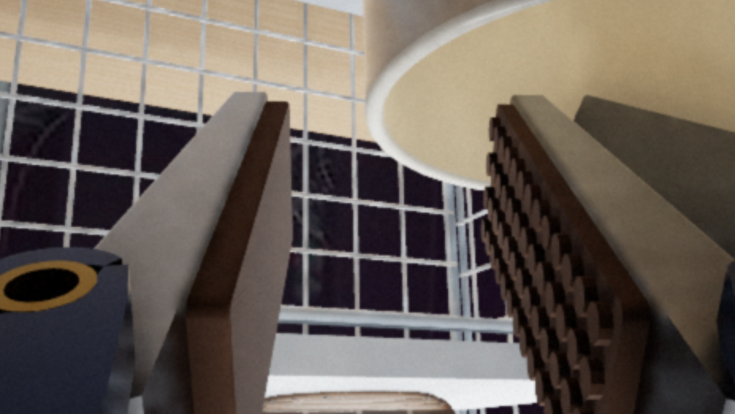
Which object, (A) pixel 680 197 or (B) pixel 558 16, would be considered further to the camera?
(B) pixel 558 16

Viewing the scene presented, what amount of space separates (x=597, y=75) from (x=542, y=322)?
0.09 m

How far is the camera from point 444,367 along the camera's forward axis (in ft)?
0.63

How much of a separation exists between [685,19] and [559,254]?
100 millimetres

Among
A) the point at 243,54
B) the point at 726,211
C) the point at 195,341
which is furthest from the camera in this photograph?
the point at 243,54

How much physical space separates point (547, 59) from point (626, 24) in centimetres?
1.7

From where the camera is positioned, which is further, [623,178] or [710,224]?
[710,224]

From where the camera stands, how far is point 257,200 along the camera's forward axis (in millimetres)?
71

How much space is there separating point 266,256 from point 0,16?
0.39 meters

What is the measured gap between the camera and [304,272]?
0.34 metres

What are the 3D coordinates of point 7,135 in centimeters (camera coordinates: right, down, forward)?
(-13.9, -2.7, 30.3)

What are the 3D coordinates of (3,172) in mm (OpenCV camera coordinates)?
(-138, -13, 299)

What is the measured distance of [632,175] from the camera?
0.249ft

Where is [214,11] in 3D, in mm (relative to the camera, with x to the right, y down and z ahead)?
(-80, -102, 411)

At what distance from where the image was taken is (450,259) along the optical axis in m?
0.38

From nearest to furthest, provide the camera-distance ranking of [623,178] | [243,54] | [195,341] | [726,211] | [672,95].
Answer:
[195,341] < [623,178] < [726,211] < [672,95] < [243,54]

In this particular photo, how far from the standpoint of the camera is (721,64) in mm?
141

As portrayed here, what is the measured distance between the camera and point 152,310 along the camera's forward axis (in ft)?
0.17

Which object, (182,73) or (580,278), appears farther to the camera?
(182,73)

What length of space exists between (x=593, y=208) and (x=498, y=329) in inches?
5.49

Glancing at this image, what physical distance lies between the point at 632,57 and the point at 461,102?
0.118 feet

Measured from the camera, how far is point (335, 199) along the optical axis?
35.7 centimetres

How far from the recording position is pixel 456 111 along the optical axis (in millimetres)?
141
